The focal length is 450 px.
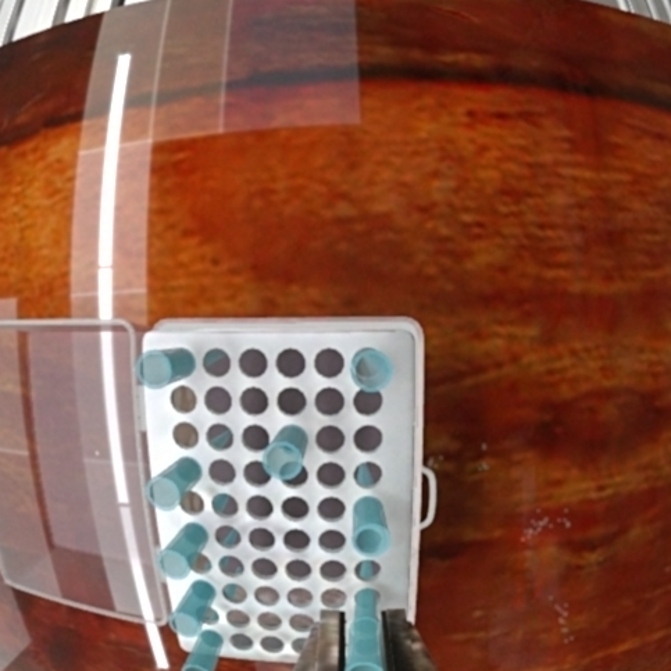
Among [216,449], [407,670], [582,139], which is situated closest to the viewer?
[407,670]

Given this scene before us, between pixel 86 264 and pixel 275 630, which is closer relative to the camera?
pixel 275 630

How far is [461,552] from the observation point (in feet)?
0.592

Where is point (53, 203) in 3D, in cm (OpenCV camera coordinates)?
(-13.5, -6.2, 18.1)

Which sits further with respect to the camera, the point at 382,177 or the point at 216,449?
the point at 382,177

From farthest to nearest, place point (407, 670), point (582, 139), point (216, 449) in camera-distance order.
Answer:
point (582, 139), point (216, 449), point (407, 670)

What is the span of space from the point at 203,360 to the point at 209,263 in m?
0.069

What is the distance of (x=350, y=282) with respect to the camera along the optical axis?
7.00 inches

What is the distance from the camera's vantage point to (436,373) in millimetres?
178

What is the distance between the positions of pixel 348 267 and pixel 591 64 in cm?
16.1

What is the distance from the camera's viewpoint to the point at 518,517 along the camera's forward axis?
179 mm

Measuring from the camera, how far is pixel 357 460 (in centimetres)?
12.2

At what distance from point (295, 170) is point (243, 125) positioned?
0.032m

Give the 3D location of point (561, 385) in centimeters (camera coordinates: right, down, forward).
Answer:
(9.7, 2.2, 17.7)

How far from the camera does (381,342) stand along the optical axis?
0.120 m

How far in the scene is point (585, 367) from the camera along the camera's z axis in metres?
0.176

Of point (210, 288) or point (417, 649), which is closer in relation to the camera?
point (417, 649)

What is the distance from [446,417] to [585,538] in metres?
0.098

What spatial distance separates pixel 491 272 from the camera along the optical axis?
0.577 feet

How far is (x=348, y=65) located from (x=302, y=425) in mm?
153

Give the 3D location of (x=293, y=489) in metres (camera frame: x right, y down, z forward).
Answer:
(-0.012, 0.044, 0.123)

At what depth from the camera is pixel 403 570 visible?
12.3 centimetres

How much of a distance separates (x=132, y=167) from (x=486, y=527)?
0.224 m
